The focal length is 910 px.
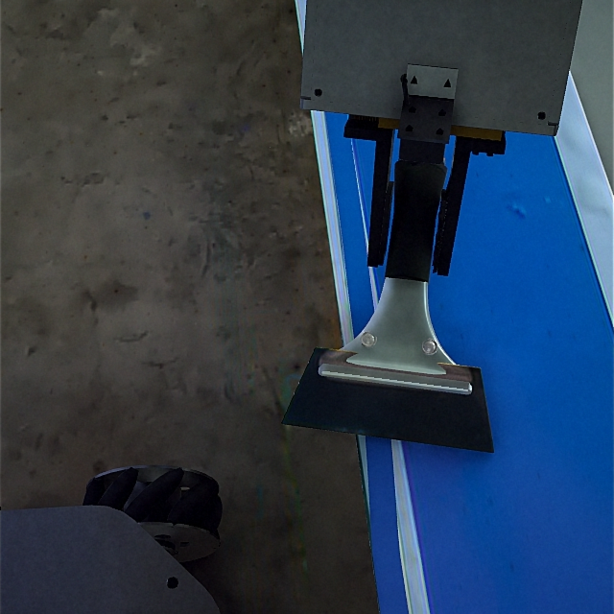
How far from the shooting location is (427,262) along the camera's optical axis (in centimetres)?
53.7

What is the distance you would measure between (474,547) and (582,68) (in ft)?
1.278

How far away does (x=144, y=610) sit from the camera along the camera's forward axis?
93.5 centimetres

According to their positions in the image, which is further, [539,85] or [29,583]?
[29,583]

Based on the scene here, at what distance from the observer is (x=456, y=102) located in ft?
1.627

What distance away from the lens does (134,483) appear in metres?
1.142

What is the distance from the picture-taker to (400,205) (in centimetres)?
54.9

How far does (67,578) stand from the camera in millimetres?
954

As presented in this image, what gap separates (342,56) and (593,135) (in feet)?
0.844

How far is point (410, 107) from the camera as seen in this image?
0.487 m

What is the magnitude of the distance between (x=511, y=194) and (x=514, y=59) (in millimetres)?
166

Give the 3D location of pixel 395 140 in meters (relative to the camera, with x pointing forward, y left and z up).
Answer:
(0.664, -0.065, 0.121)

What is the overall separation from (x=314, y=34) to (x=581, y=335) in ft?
0.827

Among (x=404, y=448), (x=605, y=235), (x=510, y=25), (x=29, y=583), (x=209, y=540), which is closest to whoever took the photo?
(x=510, y=25)

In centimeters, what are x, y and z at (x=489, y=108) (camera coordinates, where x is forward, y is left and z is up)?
(49.4, -9.9, 10.7)

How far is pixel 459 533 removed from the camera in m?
0.516

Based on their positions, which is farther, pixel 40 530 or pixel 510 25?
pixel 40 530
